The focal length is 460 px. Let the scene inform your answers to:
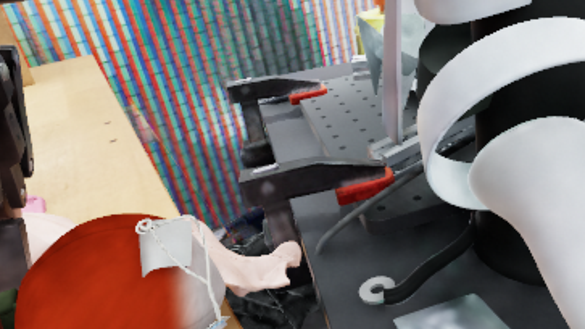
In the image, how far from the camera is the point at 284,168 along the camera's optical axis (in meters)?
0.32

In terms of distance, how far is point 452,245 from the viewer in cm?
25.8

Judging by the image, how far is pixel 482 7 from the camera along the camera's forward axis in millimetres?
181

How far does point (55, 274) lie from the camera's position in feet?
0.64

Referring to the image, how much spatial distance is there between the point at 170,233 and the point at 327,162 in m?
0.14

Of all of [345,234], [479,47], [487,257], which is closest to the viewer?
[479,47]

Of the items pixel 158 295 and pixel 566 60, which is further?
pixel 158 295

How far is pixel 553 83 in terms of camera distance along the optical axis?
18.7cm

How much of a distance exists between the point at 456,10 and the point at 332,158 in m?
0.15

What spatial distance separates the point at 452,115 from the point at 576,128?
5.7 cm

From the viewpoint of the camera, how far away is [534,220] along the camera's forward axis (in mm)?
160

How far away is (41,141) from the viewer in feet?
2.20

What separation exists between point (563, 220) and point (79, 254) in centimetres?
18.2

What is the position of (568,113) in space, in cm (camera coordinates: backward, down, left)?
(-19.2, -2.3, -12.5)

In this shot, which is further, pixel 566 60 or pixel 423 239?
pixel 423 239

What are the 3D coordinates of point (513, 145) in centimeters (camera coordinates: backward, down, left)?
(-16.3, -0.7, -8.3)

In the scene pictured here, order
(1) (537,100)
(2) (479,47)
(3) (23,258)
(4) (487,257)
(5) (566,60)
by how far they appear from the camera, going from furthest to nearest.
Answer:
(4) (487,257)
(3) (23,258)
(1) (537,100)
(2) (479,47)
(5) (566,60)

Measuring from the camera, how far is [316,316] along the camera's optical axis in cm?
147.6

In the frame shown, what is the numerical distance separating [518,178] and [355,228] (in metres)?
0.17

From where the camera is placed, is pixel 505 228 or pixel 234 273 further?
pixel 234 273

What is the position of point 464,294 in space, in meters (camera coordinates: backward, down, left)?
(-0.245, 0.071, -0.095)

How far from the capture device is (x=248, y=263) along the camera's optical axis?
33.0cm

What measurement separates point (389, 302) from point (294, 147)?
0.24 metres
